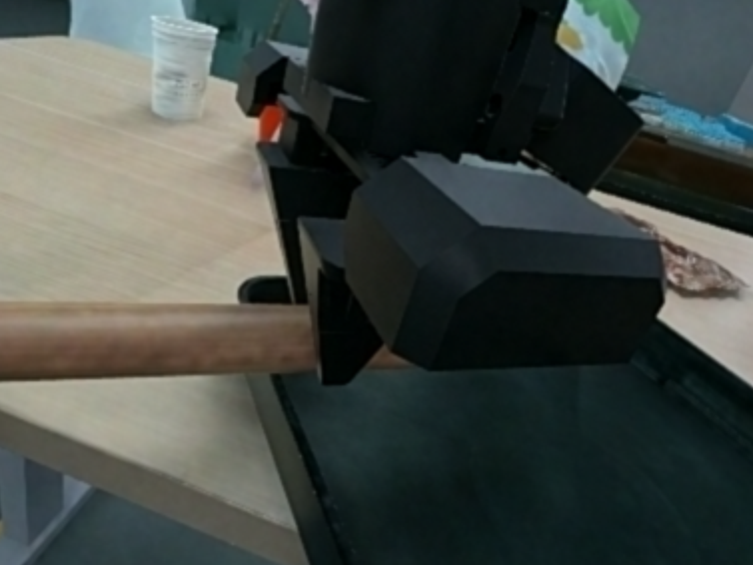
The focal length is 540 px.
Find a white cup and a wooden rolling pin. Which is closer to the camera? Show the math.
White cup: pixel (172, 44), depth ~ 58.9 cm
Wooden rolling pin: pixel (122, 342), depth ~ 17.1 cm
Depths: 17.1 < 58.9
Closer: wooden rolling pin
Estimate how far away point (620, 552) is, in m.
0.232
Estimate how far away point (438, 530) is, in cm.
22.0
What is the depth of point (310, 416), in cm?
25.8
